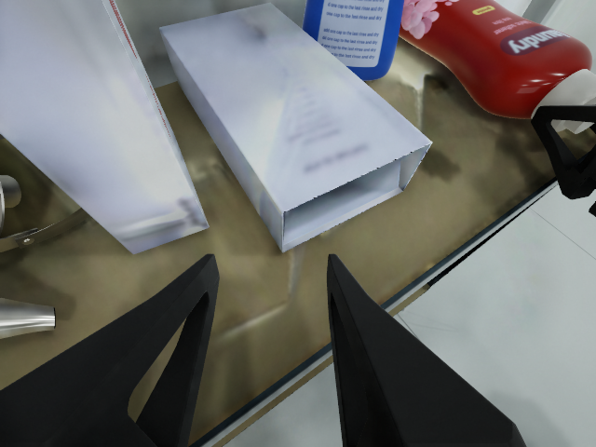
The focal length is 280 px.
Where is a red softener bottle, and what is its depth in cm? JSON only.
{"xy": [502, 71], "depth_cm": 23.8}
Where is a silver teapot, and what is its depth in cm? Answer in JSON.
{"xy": [16, 318], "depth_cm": 13.9}
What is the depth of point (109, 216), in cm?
15.6
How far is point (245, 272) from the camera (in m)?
0.188
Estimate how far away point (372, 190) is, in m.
0.208
